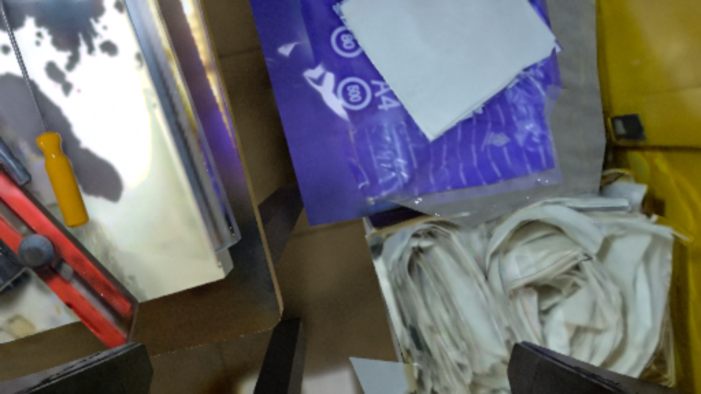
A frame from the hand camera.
From the end effector fingertips to the screwdriver at pixel (67, 189) it is 0.266m.
The horizontal offset in the image from the tool tip to point (136, 233) is 0.126m to the left.
Along where the gripper points, the separation between its tips and point (136, 233) is 0.188m.
To be level with point (10, 289), the gripper must still advance 0.168m.
Measured against the claw, point (48, 322) lies left.
Depth-wise, along the approach, point (48, 322) lies in front of the fingers by 0.158m.
